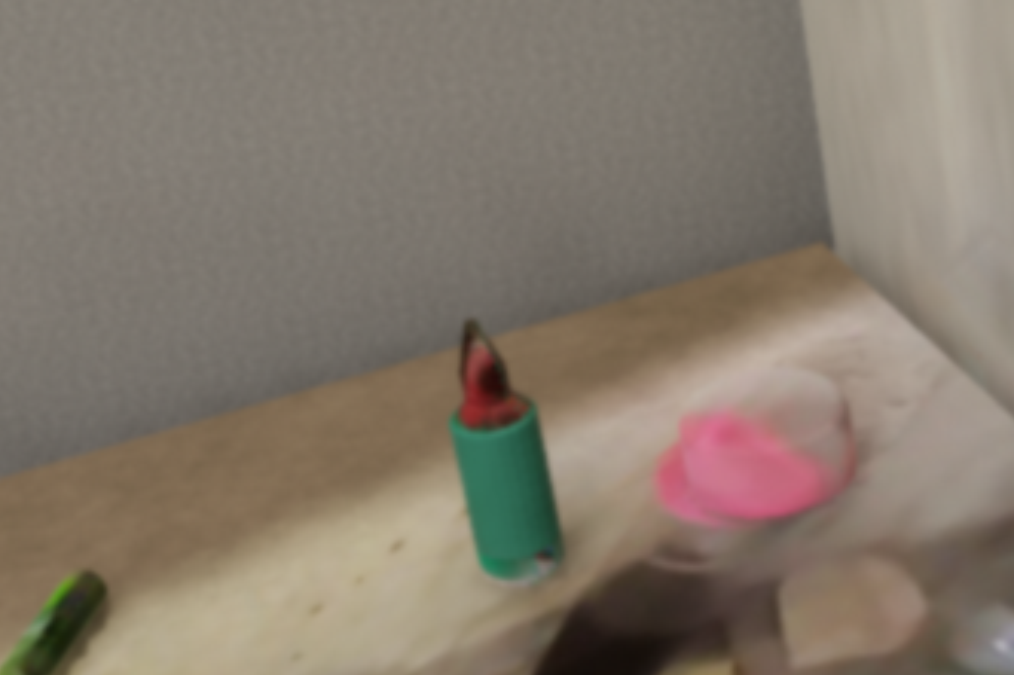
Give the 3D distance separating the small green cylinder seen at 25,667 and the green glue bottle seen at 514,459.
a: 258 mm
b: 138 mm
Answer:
a: 258 mm
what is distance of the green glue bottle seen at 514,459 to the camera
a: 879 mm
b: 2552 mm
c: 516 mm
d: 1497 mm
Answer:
a: 879 mm
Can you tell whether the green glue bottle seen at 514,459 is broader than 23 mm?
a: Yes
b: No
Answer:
a: Yes
